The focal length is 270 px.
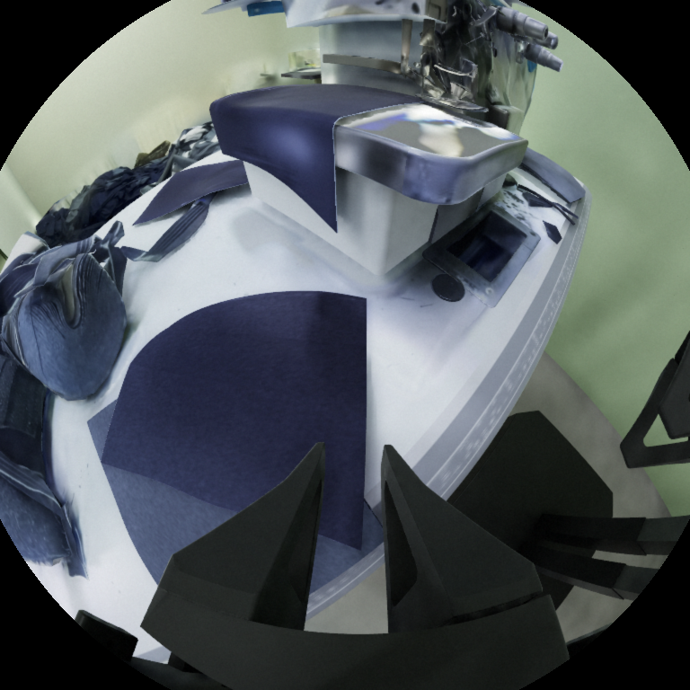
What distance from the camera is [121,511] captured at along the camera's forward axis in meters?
0.104

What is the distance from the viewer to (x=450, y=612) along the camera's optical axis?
0.95 inches

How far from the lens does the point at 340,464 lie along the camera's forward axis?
123 millimetres

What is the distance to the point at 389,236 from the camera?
144 mm

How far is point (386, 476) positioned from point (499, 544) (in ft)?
0.172

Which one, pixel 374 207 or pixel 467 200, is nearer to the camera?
pixel 374 207

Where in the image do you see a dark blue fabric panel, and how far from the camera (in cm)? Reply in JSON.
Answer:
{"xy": [305, 153], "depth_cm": 11.1}

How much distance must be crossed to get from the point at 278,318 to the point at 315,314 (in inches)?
0.99

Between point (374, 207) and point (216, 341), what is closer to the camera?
point (374, 207)

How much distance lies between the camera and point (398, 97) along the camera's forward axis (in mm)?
113

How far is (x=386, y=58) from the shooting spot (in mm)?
108

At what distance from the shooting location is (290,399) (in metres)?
0.139

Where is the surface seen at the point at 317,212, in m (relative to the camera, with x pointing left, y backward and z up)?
(0.016, -0.142, 0.078)

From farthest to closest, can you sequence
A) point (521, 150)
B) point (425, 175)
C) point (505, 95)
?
point (505, 95)
point (521, 150)
point (425, 175)

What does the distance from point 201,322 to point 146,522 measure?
0.142 meters

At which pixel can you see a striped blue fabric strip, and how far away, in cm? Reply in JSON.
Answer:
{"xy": [134, 254], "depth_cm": 19.2}

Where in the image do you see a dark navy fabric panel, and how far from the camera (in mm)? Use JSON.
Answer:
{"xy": [246, 363], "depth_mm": 151}

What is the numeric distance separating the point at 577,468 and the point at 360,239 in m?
0.903

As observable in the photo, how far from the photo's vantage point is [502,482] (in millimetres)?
542

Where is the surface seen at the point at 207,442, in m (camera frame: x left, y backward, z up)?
(0.076, -0.127, -0.054)
